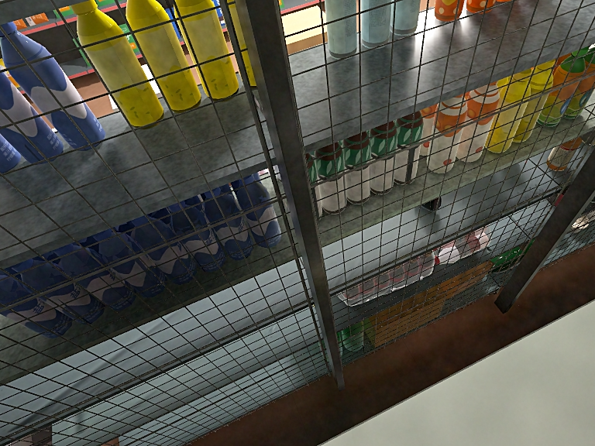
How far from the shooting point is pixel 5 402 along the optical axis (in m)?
1.071

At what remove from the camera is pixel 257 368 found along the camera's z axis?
1.321 meters

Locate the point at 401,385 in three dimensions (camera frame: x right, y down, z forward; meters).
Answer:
(0.490, 0.763, 1.749)

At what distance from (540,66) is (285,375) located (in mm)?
1486

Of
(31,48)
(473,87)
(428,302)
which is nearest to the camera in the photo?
(31,48)

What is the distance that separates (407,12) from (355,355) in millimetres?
1399

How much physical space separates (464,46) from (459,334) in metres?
1.495

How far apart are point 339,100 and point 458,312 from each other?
5.166 ft

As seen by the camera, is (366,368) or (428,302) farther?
(366,368)

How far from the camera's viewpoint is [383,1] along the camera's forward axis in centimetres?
71.3

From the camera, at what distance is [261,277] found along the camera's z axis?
3.866 feet

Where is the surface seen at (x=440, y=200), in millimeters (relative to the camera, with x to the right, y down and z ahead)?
(460, -70, 1190)

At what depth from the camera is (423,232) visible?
1.186m

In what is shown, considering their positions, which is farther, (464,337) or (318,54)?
(464,337)

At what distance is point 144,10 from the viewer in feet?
1.974

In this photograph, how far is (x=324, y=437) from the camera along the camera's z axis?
167.7 cm

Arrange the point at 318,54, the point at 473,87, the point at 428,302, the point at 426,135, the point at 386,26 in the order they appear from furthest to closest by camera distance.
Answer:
the point at 428,302 → the point at 426,135 → the point at 318,54 → the point at 386,26 → the point at 473,87

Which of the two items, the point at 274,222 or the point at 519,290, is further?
the point at 519,290

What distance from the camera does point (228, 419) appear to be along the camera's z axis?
5.371 feet

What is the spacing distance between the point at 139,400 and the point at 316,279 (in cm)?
86.4

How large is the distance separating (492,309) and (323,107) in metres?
1.658

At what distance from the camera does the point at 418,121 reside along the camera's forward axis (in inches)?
31.53

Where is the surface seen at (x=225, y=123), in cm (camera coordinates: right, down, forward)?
(-13.1, -18.4, 71.4)
